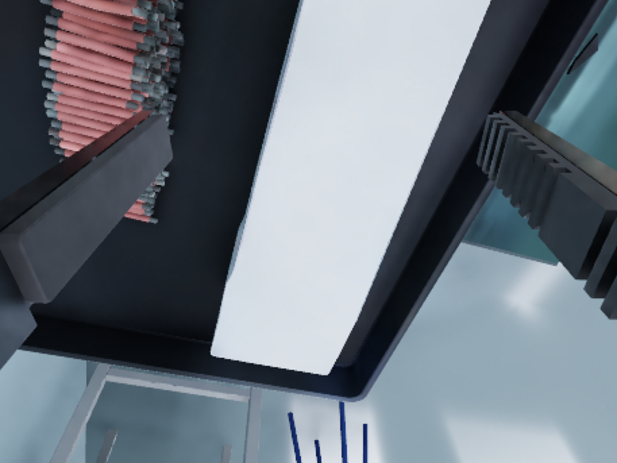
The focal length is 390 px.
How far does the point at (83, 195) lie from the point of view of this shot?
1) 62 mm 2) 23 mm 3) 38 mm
1) 62 mm
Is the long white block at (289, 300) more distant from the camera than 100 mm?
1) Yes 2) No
1) Yes
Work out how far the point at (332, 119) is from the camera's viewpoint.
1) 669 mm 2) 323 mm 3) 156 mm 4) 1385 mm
3) 156 mm
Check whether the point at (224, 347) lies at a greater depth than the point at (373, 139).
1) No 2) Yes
2) Yes
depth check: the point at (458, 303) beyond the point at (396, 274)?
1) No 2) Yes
2) Yes
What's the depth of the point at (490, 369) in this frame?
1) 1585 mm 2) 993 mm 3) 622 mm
1) 1585 mm
